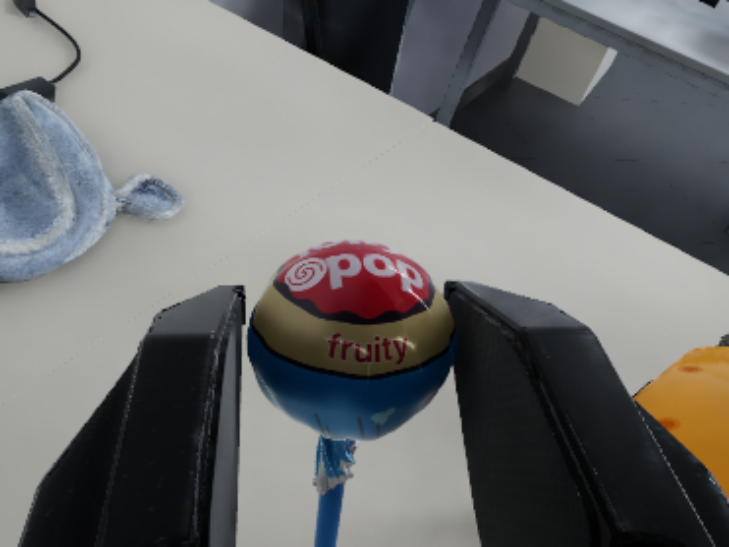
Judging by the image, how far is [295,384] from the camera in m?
0.089

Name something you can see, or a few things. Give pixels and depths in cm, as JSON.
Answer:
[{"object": "black cable", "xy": [40, 85], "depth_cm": 60.0}, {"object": "blue lollipop", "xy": [354, 359], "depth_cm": 8.7}]

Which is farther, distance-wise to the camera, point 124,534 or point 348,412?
point 348,412

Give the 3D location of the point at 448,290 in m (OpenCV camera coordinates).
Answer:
(0.011, 0.002, 0.104)

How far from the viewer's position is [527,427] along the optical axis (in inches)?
2.81

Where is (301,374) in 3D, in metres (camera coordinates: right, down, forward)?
(-0.007, 0.012, 0.088)

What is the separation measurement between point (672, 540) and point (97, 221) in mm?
489

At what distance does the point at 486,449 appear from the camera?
86mm

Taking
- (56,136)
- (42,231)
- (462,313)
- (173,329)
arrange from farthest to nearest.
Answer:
(56,136)
(42,231)
(462,313)
(173,329)

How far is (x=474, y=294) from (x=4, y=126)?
46.7 cm

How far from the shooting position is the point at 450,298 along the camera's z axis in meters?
0.103

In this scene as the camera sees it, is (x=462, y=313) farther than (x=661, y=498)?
Yes

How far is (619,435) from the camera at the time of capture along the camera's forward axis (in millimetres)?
64

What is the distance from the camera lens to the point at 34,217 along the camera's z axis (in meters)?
0.457

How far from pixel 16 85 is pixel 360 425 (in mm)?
588

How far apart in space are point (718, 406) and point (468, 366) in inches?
5.10

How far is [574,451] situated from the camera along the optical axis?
0.062 metres

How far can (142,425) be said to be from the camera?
0.063m
